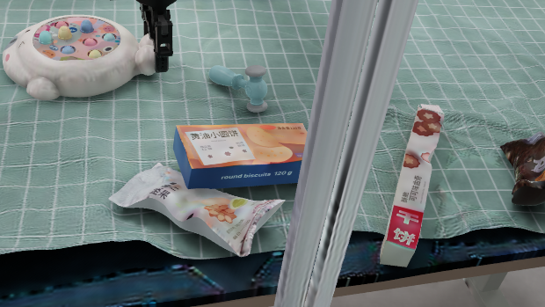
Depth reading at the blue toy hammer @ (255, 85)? About 105.8 cm
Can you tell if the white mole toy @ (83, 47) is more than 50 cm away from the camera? Yes
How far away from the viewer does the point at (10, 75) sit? About 106.5 cm
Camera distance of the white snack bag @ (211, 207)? About 86.7 cm
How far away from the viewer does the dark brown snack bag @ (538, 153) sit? About 101.7 cm
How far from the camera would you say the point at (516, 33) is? About 138.9 cm
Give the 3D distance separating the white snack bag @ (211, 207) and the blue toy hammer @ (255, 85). About 26.7 cm
